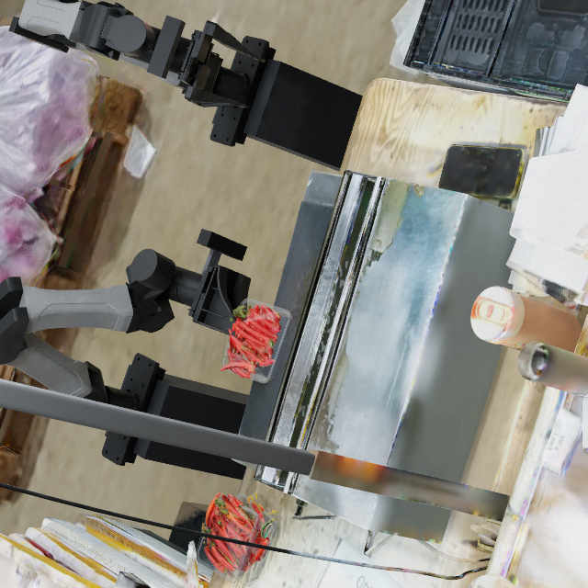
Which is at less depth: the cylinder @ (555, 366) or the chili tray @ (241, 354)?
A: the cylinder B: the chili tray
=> A
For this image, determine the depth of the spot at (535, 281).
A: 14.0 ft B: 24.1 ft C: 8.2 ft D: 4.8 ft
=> C
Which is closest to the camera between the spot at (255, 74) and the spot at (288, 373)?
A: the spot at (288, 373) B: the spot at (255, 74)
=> A
